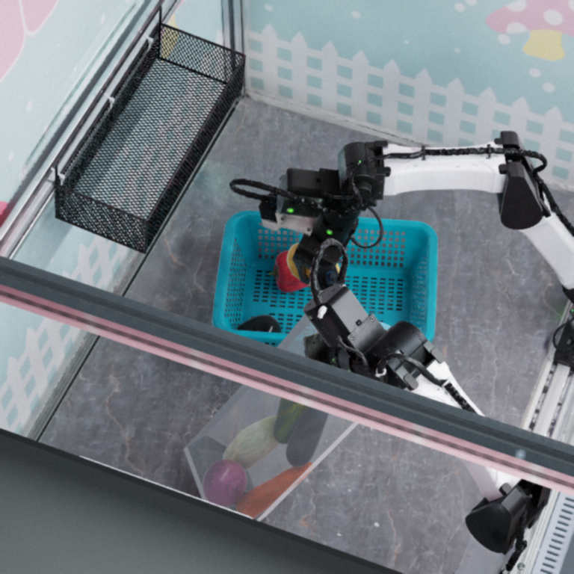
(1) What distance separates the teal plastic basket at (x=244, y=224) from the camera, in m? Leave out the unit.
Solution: 2.7
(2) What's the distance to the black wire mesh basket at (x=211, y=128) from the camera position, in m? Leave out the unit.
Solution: 2.4
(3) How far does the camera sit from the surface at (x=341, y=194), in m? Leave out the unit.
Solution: 2.3
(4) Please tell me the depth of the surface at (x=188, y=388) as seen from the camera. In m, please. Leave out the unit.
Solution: 2.6
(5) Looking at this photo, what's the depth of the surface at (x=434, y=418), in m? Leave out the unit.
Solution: 1.4
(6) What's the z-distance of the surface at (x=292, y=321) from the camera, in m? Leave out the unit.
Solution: 2.6
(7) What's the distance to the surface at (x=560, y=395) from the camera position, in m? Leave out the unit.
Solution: 2.6
